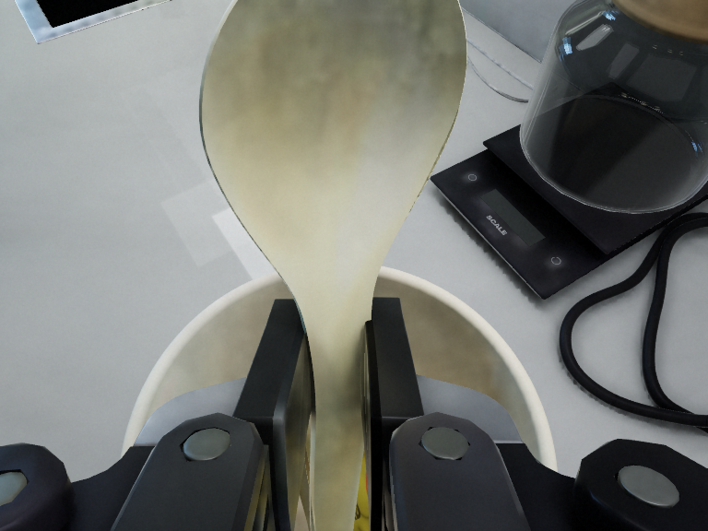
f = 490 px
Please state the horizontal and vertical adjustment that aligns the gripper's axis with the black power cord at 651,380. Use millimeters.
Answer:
To line the gripper up with the black power cord at 651,380 in its own frame, it should move 172 millimeters right and 113 millimeters down.
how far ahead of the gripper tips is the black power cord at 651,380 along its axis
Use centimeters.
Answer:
About 15.3 centimeters.
